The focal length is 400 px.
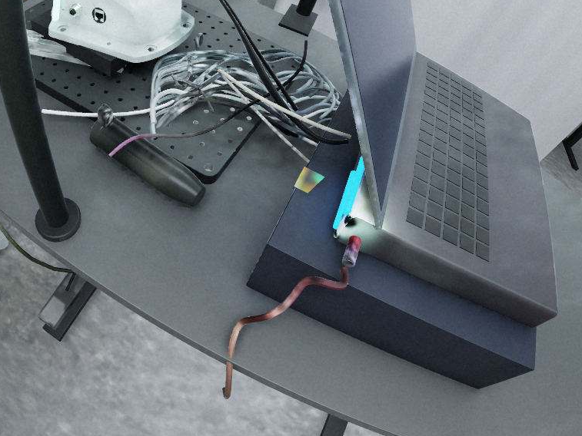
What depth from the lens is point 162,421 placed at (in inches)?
43.53

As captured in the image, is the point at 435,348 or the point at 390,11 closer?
the point at 390,11

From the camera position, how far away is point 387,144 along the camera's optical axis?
1.043 feet

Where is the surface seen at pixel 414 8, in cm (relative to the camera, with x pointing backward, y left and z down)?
(-193.0, -67.0, -116.0)

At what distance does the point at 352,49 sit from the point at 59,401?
130.0cm

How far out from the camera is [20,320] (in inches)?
43.37

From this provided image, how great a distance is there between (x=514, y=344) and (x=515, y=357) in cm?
1.4

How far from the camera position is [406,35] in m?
0.416

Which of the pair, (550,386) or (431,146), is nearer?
(431,146)

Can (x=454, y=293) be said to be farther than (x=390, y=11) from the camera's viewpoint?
Yes

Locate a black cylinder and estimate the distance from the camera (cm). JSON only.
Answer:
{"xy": [134, 153], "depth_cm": 40.1}

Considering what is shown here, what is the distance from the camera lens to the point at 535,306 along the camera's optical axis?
1.079 ft

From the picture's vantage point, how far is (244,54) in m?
0.525

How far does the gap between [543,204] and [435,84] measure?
0.677 feet

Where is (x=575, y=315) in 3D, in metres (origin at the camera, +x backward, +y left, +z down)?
(-0.525, -0.461, 0.164)

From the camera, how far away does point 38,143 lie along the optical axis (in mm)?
266

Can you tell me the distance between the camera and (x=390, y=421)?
0.365 metres

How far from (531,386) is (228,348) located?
0.394 m

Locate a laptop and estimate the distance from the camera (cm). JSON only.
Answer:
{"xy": [414, 165], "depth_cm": 37.3}
